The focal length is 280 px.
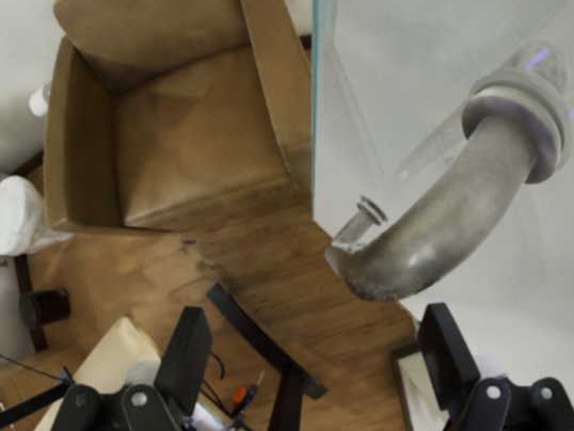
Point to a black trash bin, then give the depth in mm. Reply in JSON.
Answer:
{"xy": [50, 312], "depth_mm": 1134}

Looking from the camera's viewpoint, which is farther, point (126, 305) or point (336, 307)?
point (126, 305)

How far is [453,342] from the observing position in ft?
0.241

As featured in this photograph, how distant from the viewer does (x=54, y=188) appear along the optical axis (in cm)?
57.1

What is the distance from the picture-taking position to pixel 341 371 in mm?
1149

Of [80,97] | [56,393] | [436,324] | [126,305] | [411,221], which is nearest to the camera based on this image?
[411,221]

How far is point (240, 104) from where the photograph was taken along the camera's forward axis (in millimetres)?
785

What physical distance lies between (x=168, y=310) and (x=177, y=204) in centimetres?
72.0

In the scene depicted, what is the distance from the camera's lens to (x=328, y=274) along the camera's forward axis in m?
1.195

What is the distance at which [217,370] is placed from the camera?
3.935 ft

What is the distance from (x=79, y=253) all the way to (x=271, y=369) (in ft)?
4.058

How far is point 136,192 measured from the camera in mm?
800

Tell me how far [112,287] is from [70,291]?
374 millimetres

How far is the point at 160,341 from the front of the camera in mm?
1236

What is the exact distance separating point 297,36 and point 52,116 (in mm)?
726

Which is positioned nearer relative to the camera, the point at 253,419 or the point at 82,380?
the point at 82,380

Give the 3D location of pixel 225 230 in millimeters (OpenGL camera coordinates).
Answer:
(-277, -70, -1251)

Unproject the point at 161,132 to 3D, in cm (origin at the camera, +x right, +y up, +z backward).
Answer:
(-39.5, 25.4, -79.7)
